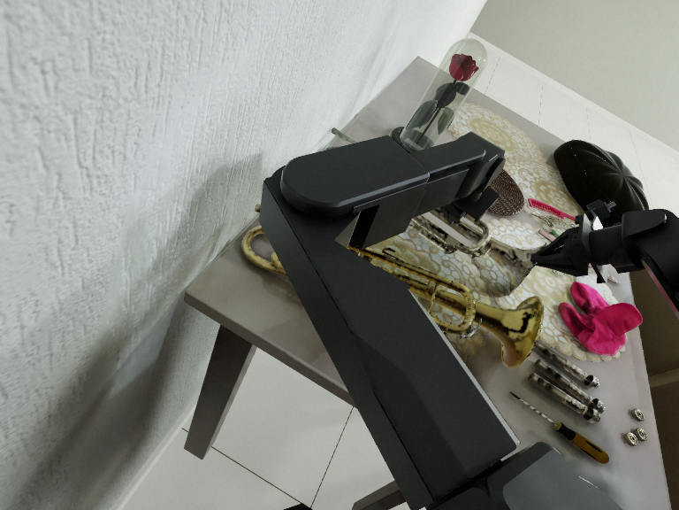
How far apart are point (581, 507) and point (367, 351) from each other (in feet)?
0.57

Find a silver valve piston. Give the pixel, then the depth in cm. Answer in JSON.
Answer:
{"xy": [540, 346], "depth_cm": 72.9}

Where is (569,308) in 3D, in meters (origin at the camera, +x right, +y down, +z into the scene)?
(0.451, 0.105, 0.817)

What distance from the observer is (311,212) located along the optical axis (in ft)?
1.32

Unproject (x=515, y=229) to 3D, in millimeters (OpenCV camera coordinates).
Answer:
(412, -59, 973)

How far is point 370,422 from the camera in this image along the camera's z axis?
0.35 metres

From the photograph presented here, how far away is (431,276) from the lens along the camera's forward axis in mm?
628

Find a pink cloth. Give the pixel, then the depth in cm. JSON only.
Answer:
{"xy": [608, 330], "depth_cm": 78.7}

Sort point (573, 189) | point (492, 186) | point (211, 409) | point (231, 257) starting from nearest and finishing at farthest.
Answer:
point (231, 257)
point (211, 409)
point (492, 186)
point (573, 189)

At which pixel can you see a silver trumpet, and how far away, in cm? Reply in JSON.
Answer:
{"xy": [516, 268], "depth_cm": 75.5}

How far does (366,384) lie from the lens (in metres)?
0.34

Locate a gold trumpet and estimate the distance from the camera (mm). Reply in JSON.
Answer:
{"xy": [519, 323], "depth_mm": 638}

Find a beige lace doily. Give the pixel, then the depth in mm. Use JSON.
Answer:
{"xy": [532, 173], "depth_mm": 1203}

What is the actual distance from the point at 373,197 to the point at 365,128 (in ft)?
2.13

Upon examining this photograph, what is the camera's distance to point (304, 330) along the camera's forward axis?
0.59m

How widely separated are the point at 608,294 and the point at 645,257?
420 millimetres

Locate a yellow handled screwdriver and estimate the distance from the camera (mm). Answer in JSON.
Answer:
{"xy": [583, 446], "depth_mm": 623}

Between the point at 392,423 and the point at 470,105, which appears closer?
the point at 392,423

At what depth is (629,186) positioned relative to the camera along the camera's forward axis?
1141mm

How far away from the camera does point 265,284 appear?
62.2 cm

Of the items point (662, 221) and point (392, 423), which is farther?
point (662, 221)

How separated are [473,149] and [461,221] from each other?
0.26 m

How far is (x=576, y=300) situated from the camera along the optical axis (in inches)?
34.11
